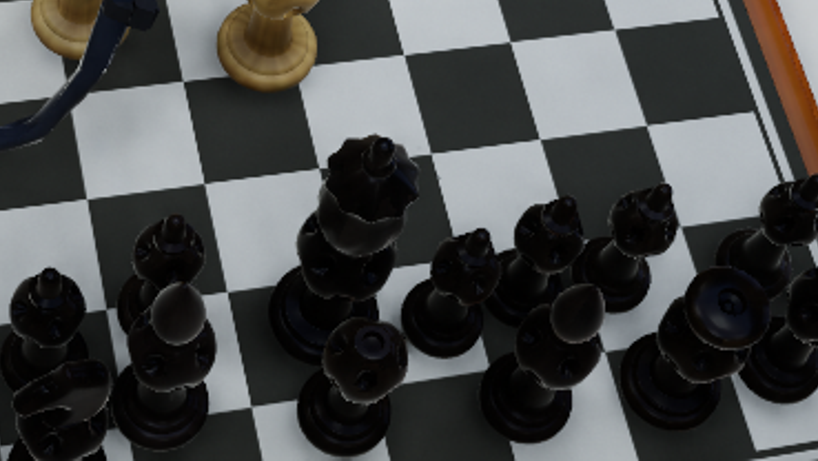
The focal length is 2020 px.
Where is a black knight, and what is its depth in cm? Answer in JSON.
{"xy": [681, 377], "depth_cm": 63.9}
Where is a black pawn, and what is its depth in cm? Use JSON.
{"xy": [466, 258], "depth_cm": 61.2}
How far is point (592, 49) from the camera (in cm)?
72.5
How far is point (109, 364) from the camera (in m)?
0.639
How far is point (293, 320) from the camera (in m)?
0.645
